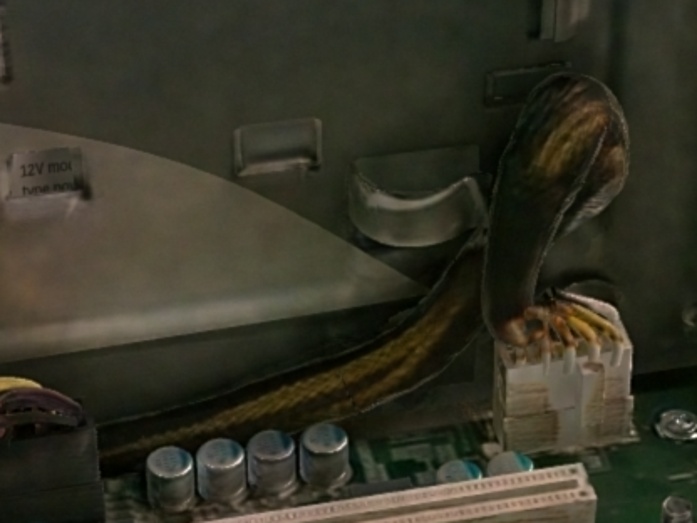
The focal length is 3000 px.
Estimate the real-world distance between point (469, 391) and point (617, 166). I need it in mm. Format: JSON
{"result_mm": 62}
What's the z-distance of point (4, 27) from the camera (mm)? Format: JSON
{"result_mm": 472}
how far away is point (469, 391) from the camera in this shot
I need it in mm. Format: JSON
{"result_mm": 542}
